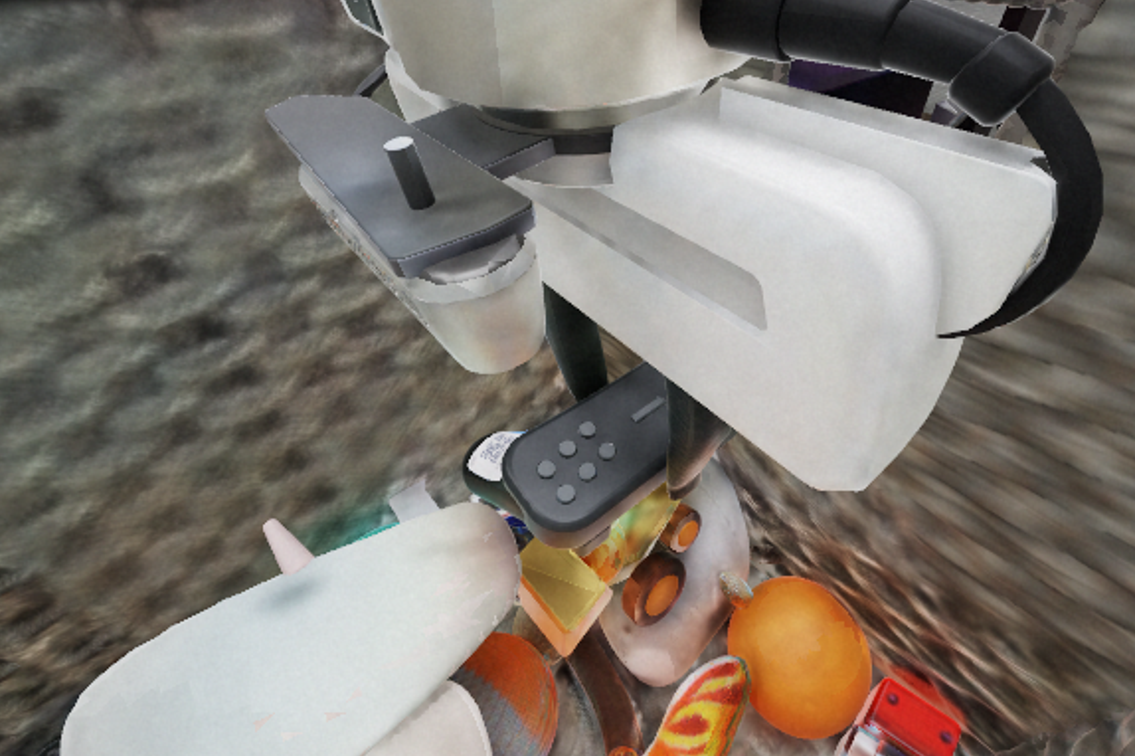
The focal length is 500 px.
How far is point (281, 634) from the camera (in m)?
0.195
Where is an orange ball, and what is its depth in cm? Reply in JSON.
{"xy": [803, 693], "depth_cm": 25.4}
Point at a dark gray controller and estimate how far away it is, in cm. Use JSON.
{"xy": [580, 491], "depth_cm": 20.9}
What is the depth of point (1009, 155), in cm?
6.9
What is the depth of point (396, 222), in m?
0.089
